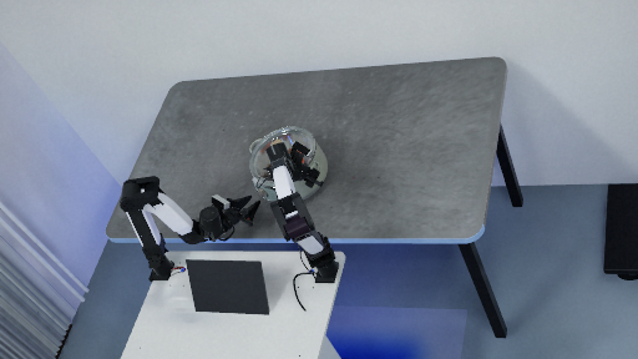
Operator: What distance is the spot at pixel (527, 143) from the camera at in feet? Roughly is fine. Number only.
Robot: 11
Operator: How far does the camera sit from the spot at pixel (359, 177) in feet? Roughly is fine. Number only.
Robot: 10
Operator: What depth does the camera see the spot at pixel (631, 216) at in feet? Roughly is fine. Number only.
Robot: 11
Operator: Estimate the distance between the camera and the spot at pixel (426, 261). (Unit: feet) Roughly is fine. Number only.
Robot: 12
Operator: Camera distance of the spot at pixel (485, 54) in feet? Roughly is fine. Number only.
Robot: 10
